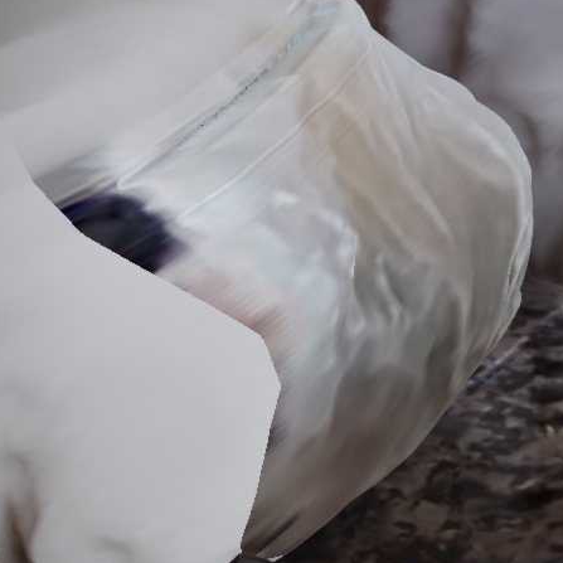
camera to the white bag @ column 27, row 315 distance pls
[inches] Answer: 20.7
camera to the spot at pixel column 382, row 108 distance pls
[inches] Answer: 22.4
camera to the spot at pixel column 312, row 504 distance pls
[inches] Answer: 21.9
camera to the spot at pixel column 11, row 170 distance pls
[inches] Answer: 20.7
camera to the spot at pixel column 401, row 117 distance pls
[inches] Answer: 22.7
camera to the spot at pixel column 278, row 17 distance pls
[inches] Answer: 22.0
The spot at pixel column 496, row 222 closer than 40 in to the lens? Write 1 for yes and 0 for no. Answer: 1
